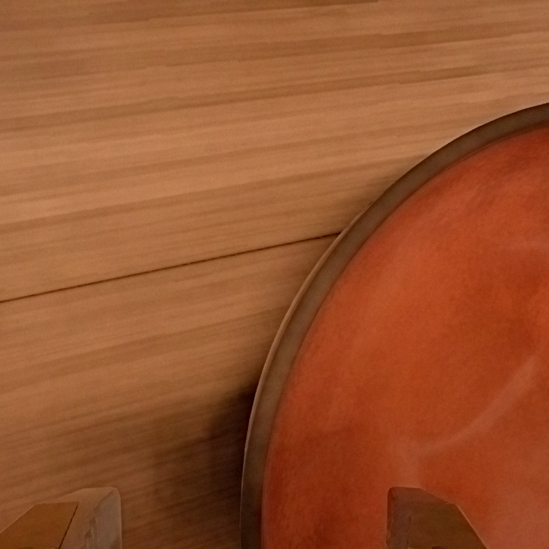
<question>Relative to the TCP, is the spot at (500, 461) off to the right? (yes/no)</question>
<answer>yes</answer>
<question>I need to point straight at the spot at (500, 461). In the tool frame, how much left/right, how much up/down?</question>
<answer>3.1 in to the right / 0.7 in down</answer>
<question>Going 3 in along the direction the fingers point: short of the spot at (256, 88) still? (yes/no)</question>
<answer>no</answer>
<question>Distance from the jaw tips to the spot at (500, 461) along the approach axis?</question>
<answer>~2.8 in</answer>
